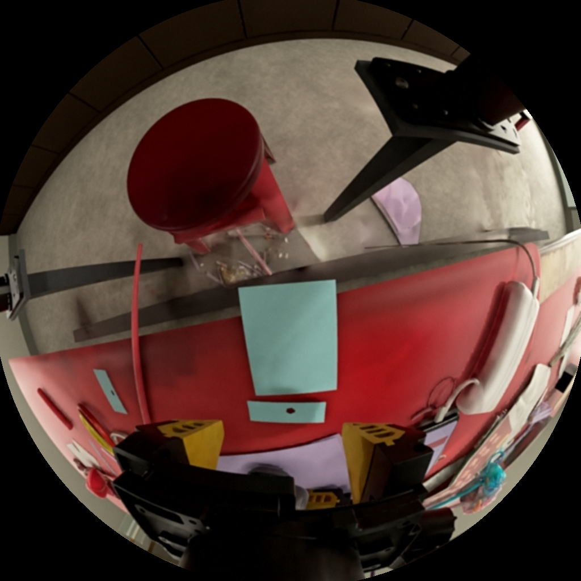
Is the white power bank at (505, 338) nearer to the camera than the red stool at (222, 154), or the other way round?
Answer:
the white power bank
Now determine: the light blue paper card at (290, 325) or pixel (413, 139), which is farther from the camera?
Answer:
pixel (413, 139)
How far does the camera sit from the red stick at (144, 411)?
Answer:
about 147mm
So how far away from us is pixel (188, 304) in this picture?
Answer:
about 871mm
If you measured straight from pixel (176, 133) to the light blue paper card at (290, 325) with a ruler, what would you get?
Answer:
about 491mm
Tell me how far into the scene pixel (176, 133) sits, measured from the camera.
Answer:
about 316mm
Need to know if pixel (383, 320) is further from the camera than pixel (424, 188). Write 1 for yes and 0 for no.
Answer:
0
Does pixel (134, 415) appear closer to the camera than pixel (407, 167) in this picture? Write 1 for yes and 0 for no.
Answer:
1
